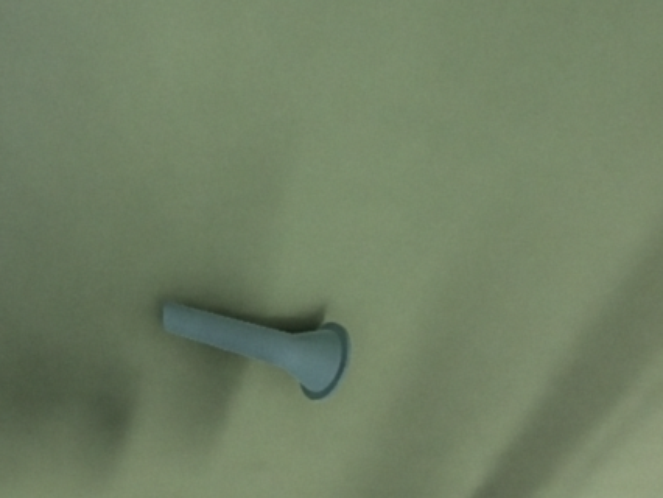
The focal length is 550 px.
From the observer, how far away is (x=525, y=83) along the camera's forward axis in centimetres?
16.3

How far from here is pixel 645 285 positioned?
0.784 feet

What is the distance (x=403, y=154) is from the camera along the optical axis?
15.1 cm

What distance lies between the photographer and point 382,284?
0.16m

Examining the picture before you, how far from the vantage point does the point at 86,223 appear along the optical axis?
0.365 feet

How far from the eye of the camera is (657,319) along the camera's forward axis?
0.26m

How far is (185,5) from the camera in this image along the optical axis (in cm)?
11.0

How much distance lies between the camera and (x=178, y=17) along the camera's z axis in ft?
0.36

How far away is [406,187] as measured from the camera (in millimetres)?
155
